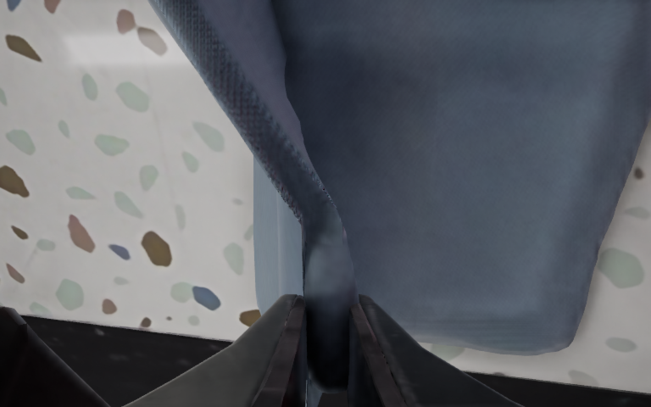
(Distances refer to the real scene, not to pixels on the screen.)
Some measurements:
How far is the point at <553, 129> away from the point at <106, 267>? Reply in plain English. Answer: I'd say 21.5 centimetres.
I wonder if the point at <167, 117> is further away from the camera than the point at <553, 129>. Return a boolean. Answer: true
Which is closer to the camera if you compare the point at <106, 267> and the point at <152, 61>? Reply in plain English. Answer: The point at <152, 61> is nearer.
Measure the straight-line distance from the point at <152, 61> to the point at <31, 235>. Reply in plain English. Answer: Approximately 12.3 centimetres.
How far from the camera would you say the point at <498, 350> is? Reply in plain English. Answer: Maybe 26.0 centimetres.
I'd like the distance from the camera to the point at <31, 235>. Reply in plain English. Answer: About 31.9 centimetres from the camera.
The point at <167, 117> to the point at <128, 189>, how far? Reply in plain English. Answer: 4.4 centimetres or so.
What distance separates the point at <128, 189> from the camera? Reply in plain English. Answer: 28.8 centimetres from the camera.
